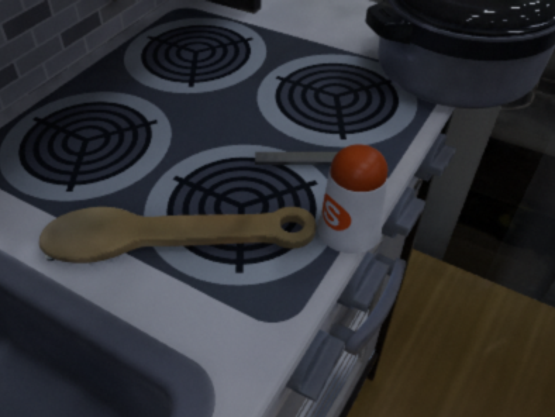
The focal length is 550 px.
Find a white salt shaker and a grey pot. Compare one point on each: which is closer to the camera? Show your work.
White salt shaker: at (361, 197), depth: about 27.9 cm
Grey pot: at (409, 58), depth: about 38.2 cm
Comparison: 27.9 < 38.2
Closer to the camera: white salt shaker
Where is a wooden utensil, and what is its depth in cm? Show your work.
Pixel: (78, 231)
Edge pixels: (40, 235), (315, 235)
Span in pixels = 315 - 40 = 275 px
Real span: about 15.7 cm
Depth = focal length * real span / span in pixels = 550 * 15.7 / 275 = 31.4 cm
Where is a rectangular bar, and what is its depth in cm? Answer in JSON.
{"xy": [271, 159], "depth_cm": 35.8}
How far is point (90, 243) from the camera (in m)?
0.31
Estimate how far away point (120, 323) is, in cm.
27.9
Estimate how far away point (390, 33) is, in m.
0.37
